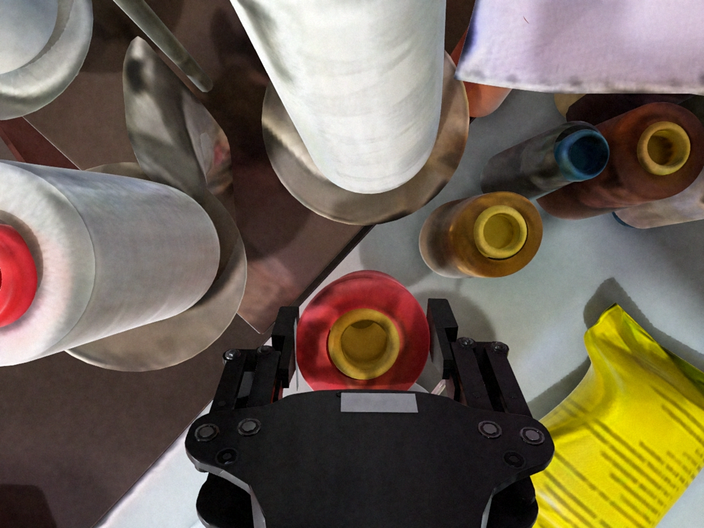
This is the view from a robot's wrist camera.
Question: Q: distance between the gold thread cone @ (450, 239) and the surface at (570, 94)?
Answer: 0.147m.

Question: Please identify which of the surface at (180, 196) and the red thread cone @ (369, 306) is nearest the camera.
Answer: The red thread cone @ (369, 306).

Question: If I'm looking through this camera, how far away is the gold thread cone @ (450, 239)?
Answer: 0.249m.

